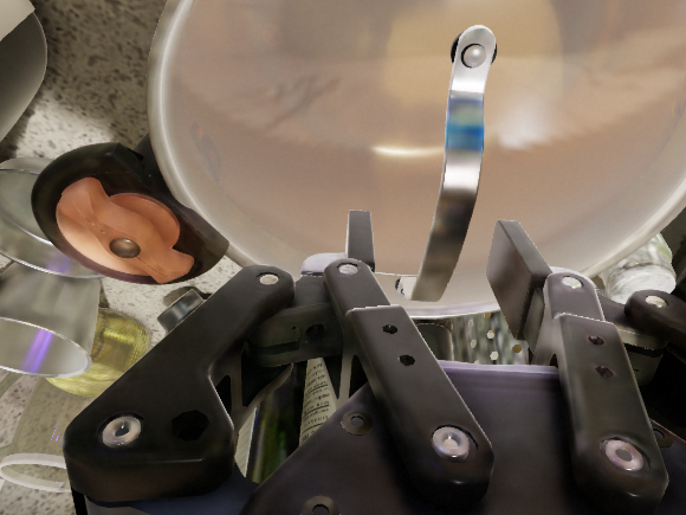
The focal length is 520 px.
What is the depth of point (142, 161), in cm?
22.1
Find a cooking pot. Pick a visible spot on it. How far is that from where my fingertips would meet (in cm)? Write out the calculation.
Where the fingertips would meet: at (428, 238), depth ≈ 17.3 cm
Cooking pot: at (136, 211), depth ≈ 22.6 cm
Forward = object depth - fingertip depth = 22.6 - 17.3 = 5.3 cm
Right of the fingertips ≈ -12.1 cm
Down from the fingertips ≈ -1.0 cm
Distance = sqrt(forward^2 + right^2 + down^2) = sqrt(5.3^2 + (-12.1)^2 + (-1.0)^2) = 13.2 cm
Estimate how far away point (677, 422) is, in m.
0.12
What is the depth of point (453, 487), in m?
0.07
